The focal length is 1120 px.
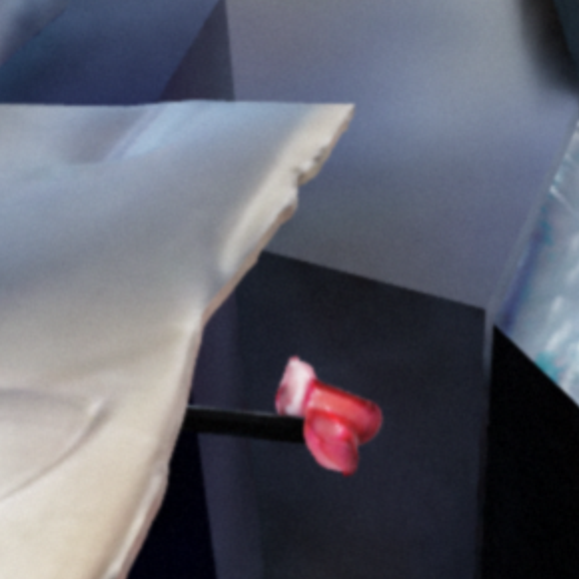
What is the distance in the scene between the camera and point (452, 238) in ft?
2.01

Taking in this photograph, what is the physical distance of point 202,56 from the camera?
554 mm

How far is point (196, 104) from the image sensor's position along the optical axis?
45.9 centimetres

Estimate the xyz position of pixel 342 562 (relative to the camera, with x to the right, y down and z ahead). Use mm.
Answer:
(33, 171, 691)

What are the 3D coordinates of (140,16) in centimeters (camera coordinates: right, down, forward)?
(-7.3, -13.3, 57.3)

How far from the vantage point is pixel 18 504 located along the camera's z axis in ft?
0.77

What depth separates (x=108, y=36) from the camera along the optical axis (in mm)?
546

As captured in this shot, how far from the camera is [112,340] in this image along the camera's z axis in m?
0.29

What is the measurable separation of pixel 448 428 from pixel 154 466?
0.36m

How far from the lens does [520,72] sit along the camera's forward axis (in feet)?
2.75

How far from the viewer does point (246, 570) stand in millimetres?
676

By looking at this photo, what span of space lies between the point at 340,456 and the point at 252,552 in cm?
41.4

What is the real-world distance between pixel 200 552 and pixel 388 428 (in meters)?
0.12

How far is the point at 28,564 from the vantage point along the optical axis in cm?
21.9

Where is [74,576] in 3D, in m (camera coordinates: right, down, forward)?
(-0.042, 0.056, 0.216)
